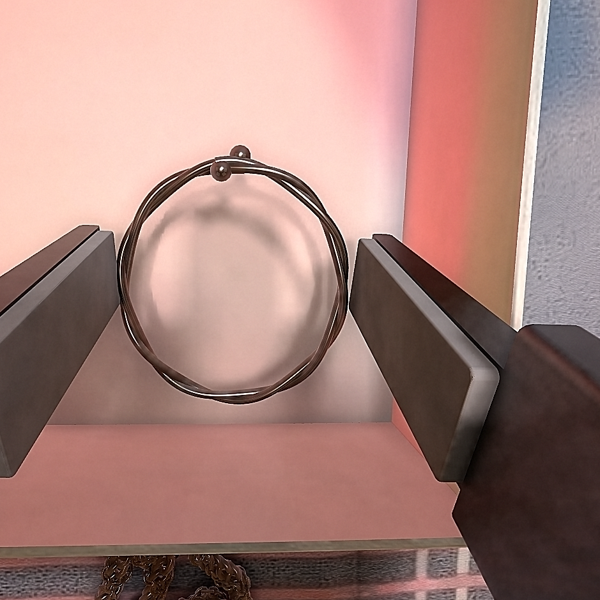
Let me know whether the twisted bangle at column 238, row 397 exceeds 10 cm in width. No
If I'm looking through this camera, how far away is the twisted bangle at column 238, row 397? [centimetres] 9.6
